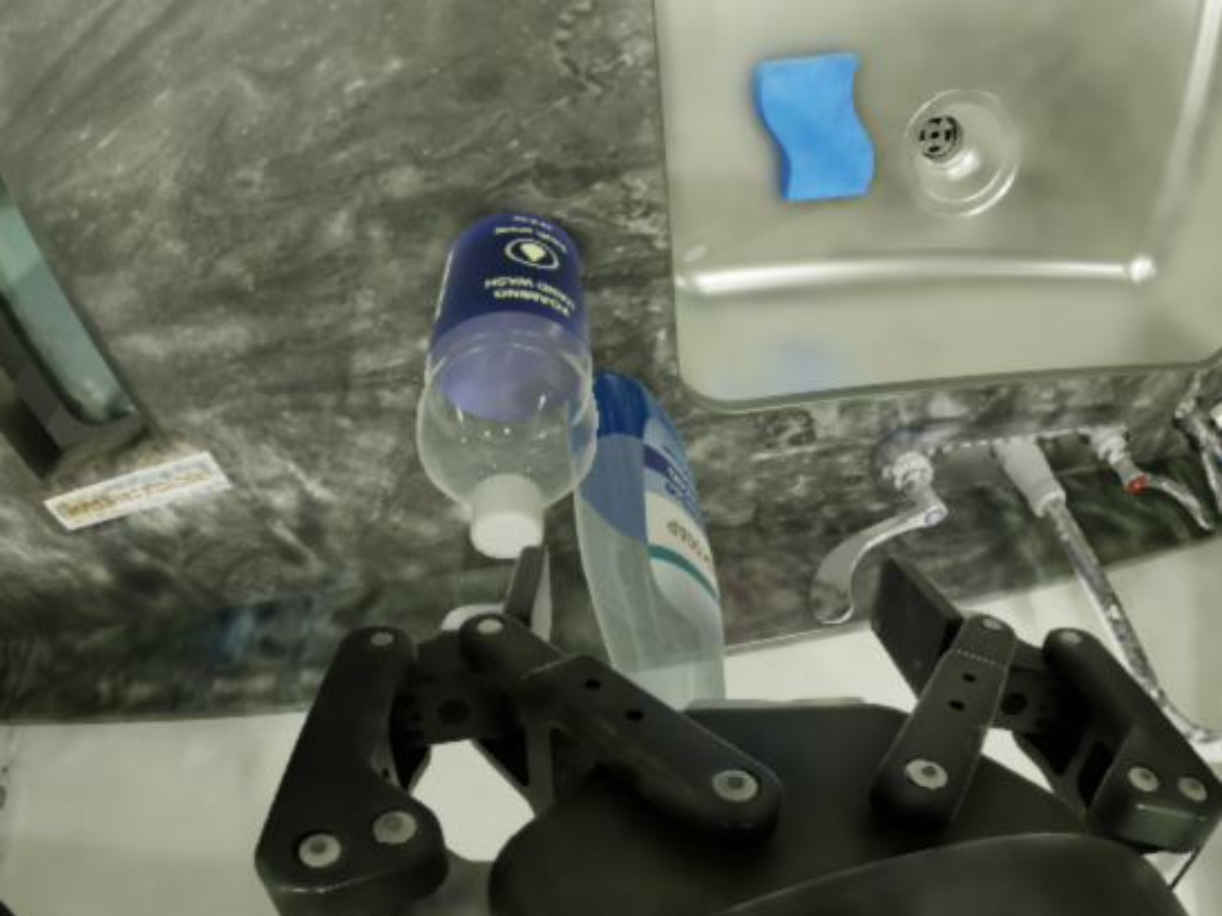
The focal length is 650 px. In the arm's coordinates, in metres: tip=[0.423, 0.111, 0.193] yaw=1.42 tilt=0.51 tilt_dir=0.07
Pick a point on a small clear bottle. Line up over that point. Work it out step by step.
Small clear bottle: pixel (506, 345)
Spot straight below the gripper: (623, 233)
Gap right in the image ≈ -0.054 m
Gap up in the image ≈ 0.018 m (measured in the arm's xy plane; from this camera angle, the point appears below the landing spot)
Image right, in the arm's axes = (cos(yaw), sin(yaw)) = (cos(1.42), sin(1.42)) = (0.150, 0.989)
Image up, in the arm's axes = (-sin(yaw), cos(yaw)) = (-0.989, 0.150)
Move = gap right × image right + gap up × image up = -0.054 × (0.150, 0.989) + 0.018 × (-0.989, 0.150) = (-0.026, -0.051) m
New position = tip + move = (0.423, 0.111) + (-0.026, -0.051) = (0.397, 0.060) m
Distance to move = √((-0.026)² + (-0.051)²) = 0.057 m
Lined up already (within 0.02 m)? 0.057 ≥ 0.02, so no
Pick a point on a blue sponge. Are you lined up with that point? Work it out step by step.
Blue sponge: pixel (807, 148)
Spot straight below the gripper: (623, 233)
Gap right in the image ≈ 0.142 m
Gap up in the image ≈ 0.016 m
Image right, in the arm's axes = (cos(yaw), sin(yaw)) = (cos(1.42), sin(1.42)) = (0.150, 0.989)
Image up, in the arm's axes = (-sin(yaw), cos(yaw)) = (-0.989, 0.150)
Move = gap right × image right + gap up × image up = 0.142 × (0.150, 0.989) + 0.016 × (-0.989, 0.150) = (0.005, 0.143) m
New position = tip + move = (0.423, 0.111) + (0.005, 0.143) = (0.428, 0.254) m
Distance to move = √(0.005² + 0.143²) = 0.143 m
Lined up (within 0.02 m)? 0.143 ≥ 0.02, so no
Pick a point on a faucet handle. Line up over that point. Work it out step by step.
Faucet handle: pixel (841, 602)
Spot straight below the gripper: (623, 233)
Gap right in the image ≈ 0.140 m
Gap up in the image ≈ -0.205 m
Image right, in the arm's axes = (cos(yaw), sin(yaw)) = (cos(1.42), sin(1.42)) = (0.150, 0.989)
Image up, in the arm's axes = (-sin(yaw), cos(yaw)) = (-0.989, 0.150)
Move = gap right × image right + gap up × image up = 0.140 × (0.150, 0.989) + (-0.205) × (-0.989, 0.150) = (0.224, 0.108) m
New position = tip + move = (0.423, 0.111) + (0.224, 0.108) = (0.647, 0.219) m
Distance to move = √(0.224² + 0.108²) = 0.249 m
Lined up already (within 0.02 m)? 0.249 ≥ 0.02, so no
